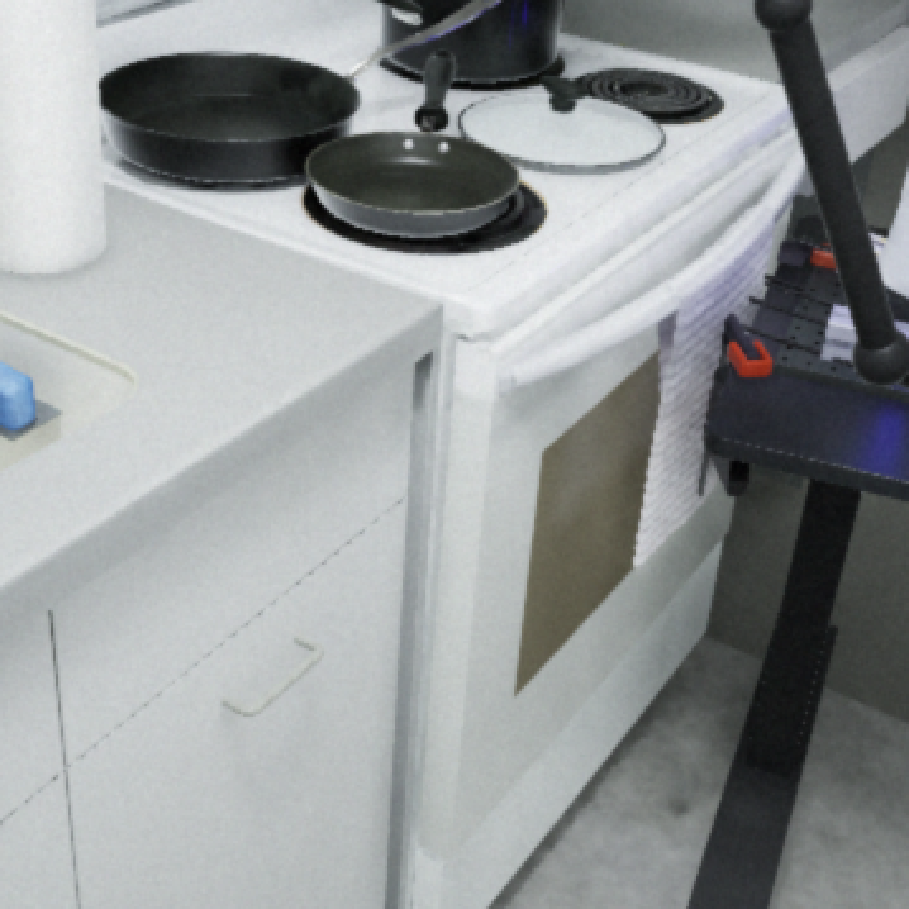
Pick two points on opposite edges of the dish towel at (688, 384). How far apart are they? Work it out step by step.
Physical size: about 37.0 cm
Edges: (647, 556), (726, 230)
Size in the image = sqrt((726 - 647)^2 + (556 - 230)^2) = 335 px
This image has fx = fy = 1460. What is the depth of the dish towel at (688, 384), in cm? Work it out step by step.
Distance from the camera = focal length * physical size / size in the image = 1460 * 37.0 / 335 = 161.3 cm
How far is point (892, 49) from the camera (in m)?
2.15
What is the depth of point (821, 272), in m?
1.73
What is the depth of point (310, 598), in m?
1.26
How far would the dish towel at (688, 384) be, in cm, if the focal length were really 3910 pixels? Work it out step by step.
Distance from the camera = focal length * physical size / size in the image = 3910 * 37.0 / 335 = 431.9 cm
